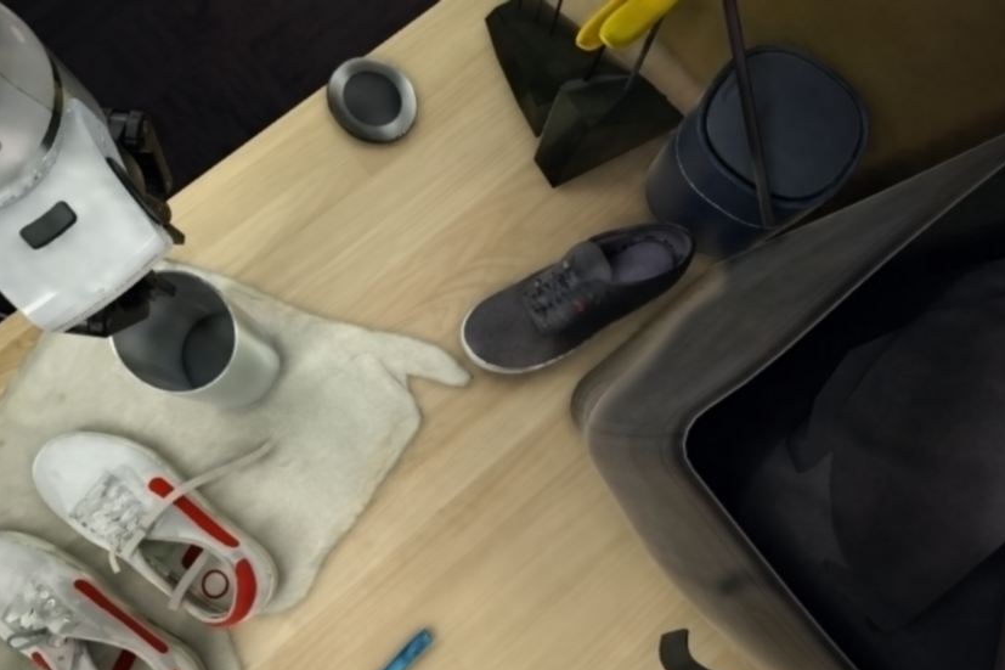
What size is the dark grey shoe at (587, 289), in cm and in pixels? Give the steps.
Physical span ≈ 22.2 cm
Endpoints: (471, 358), (689, 230)
Span in the image = sqrt((689 - 471)^2 + (358 - 230)^2) = 253 px
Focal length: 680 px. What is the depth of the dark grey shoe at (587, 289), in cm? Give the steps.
Distance = focal length * physical span / span in the image = 680 * 22.2 / 253 = 59.7 cm
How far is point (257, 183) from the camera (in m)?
0.674
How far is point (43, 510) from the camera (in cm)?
61.2
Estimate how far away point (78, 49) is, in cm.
162.0
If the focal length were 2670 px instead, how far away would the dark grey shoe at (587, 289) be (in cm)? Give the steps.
Distance = focal length * physical span / span in the image = 2670 * 22.2 / 253 = 234.3 cm
